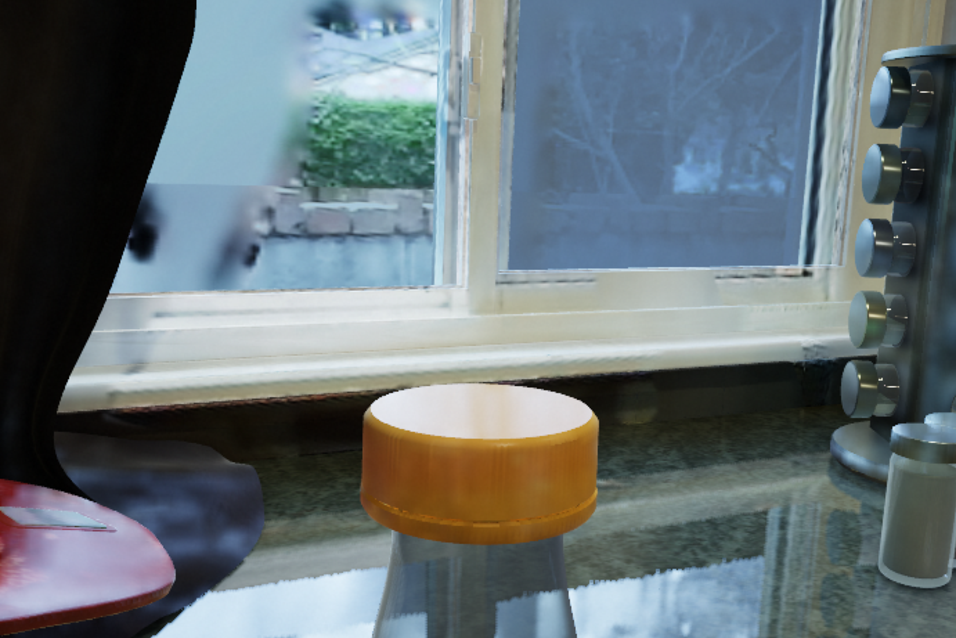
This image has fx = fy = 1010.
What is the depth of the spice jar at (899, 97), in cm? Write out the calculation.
Real span: about 4.9 cm
Edge pixels: (870, 97), (932, 97)
Apparent span = 932 - 870 = 62 px
Depth = focal length * real span / apparent span = 1010 * 4.9 / 62 = 79.8 cm
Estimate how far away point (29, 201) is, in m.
0.57
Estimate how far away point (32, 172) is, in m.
0.57
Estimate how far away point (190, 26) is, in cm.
62.7
